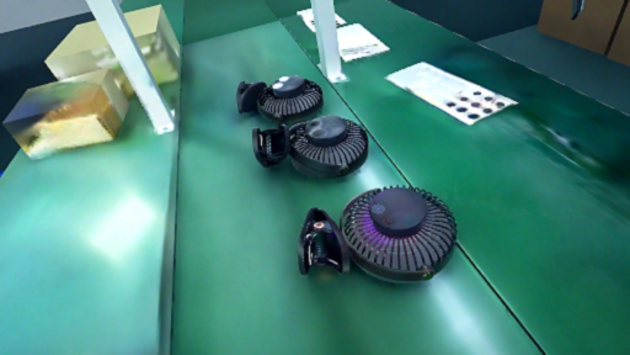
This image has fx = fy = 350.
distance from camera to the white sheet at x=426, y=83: 80.2cm.
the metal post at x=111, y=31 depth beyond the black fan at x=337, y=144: 10.1cm.
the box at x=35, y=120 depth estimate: 78.1cm.
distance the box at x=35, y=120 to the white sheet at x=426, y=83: 89.3cm.
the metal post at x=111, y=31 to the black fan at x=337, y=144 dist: 52.5cm.
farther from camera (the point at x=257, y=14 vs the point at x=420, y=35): The point at x=257, y=14.
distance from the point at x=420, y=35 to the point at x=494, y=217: 72.5cm.
